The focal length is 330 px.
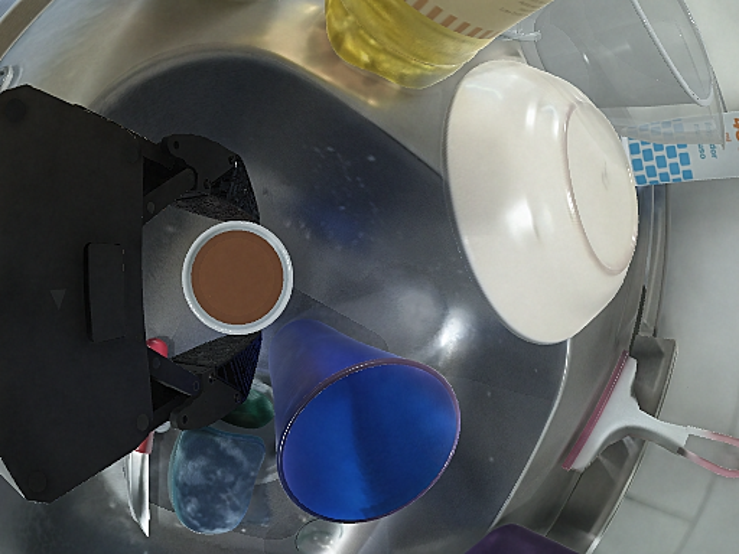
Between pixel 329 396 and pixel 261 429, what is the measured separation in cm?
8.8

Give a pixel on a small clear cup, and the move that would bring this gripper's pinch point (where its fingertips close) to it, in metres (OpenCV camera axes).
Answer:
(240, 300), offset (-0.007, 0.014, -0.011)

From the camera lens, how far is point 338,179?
0.634ft

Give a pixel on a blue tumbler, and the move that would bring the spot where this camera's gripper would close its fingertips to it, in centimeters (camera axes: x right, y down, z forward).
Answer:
(357, 397), offset (6.2, 8.2, 1.7)

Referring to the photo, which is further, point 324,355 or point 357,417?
point 357,417

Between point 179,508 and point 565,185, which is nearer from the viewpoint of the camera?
point 565,185

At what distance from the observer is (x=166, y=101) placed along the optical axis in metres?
0.125

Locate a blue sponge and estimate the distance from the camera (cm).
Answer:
(218, 465), 20.2 cm

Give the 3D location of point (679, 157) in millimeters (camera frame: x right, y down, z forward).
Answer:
(305, -117, 206)

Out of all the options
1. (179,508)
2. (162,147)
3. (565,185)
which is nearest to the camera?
(162,147)

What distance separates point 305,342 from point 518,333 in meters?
0.124

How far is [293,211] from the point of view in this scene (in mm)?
233

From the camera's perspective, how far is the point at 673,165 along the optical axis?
214mm

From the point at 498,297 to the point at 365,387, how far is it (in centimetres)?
10.5

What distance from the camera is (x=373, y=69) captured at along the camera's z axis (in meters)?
0.126

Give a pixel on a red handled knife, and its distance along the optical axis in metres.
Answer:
[139,469], 0.181 metres

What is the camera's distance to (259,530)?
0.232 m

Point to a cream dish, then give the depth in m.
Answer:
(569, 209), 0.141 m

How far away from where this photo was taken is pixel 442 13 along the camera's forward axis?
0.282 feet

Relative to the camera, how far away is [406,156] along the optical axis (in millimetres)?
155

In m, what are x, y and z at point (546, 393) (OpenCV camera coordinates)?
(0.137, 0.090, 0.219)

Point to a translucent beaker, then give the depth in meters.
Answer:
(628, 28), 0.099 meters

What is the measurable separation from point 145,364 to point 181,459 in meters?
0.187
